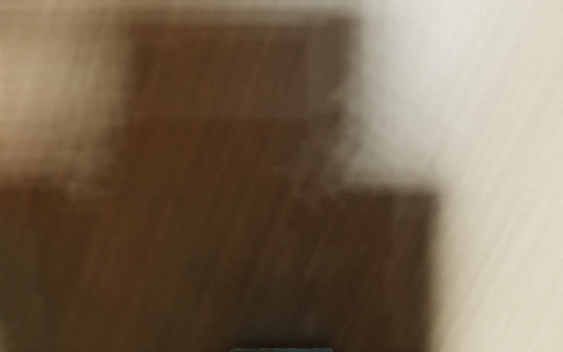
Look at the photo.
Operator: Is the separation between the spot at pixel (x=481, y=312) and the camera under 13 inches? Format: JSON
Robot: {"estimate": true}
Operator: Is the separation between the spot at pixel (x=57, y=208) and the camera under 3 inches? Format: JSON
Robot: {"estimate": false}
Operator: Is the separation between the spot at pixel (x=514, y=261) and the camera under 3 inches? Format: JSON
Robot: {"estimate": false}
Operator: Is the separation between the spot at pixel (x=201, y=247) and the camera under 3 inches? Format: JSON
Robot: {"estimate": false}
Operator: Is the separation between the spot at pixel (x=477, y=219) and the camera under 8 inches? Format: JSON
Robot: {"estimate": true}
